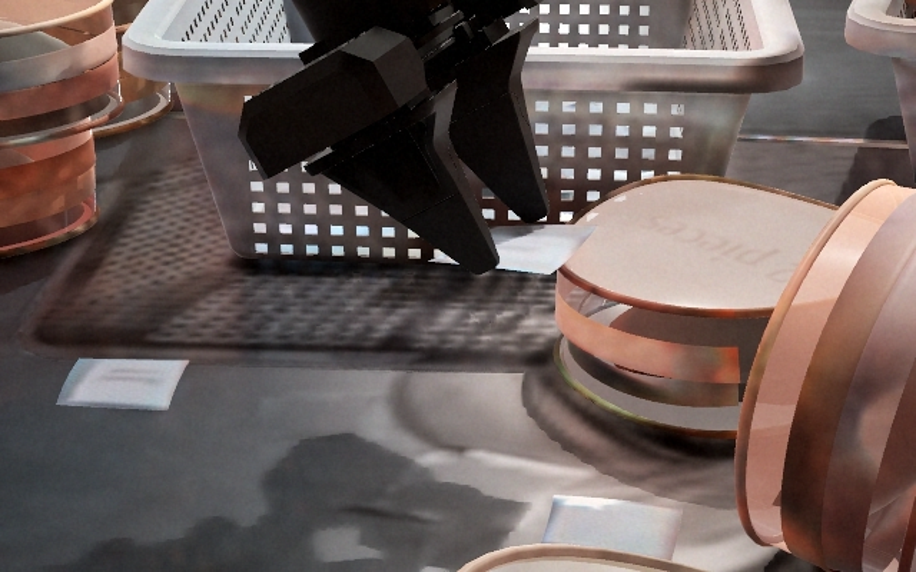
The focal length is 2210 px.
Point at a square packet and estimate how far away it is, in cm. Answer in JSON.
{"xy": [149, 393], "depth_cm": 93.5}
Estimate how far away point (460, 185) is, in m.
0.812
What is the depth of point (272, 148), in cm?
77.2
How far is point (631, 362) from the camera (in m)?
0.902
